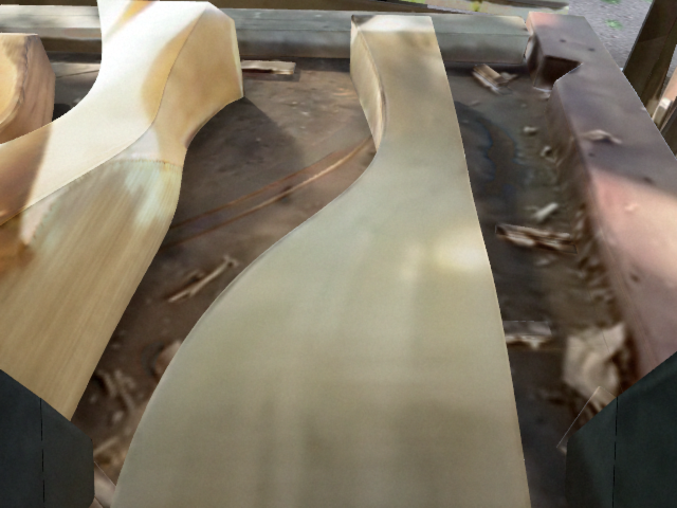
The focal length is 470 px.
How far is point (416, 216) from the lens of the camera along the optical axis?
12.5 cm

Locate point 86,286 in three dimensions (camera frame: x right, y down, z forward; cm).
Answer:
(-7.1, 0.9, 13.1)

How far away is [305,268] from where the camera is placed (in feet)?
0.31

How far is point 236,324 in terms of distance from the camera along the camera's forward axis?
0.256 ft

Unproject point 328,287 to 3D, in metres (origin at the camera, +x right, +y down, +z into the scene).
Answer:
(-0.002, 0.006, 0.088)

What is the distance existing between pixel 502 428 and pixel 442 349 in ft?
0.05

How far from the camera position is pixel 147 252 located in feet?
0.55

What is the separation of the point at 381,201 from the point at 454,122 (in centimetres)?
8.2

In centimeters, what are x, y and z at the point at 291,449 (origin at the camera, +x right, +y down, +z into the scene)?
(-0.6, 2.6, 6.3)

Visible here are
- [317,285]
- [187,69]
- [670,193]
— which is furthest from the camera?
[187,69]

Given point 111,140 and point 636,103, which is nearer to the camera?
point 111,140

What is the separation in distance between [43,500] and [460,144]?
0.17 metres

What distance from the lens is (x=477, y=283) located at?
0.09 meters

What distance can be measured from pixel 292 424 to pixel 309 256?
0.135 ft

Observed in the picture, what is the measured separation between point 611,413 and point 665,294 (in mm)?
100

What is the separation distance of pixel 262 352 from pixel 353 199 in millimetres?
73

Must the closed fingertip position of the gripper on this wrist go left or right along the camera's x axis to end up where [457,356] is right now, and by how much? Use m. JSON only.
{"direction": "right", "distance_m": 0.020}

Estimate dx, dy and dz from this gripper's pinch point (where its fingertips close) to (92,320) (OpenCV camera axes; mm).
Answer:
(-69, -13, 50)

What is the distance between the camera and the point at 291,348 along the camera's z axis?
0.07m

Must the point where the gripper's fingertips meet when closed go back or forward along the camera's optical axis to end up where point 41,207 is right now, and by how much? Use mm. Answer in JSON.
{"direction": "forward", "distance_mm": 25}

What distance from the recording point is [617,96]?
240 mm

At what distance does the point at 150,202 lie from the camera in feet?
0.55

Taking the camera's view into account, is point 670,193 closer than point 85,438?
No

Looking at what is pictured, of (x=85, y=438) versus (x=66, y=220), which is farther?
(x=66, y=220)

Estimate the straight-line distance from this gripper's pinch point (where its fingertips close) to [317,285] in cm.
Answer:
2.6

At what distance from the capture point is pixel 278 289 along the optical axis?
8.7cm

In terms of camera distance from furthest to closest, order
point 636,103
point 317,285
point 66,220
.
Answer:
1. point 636,103
2. point 66,220
3. point 317,285
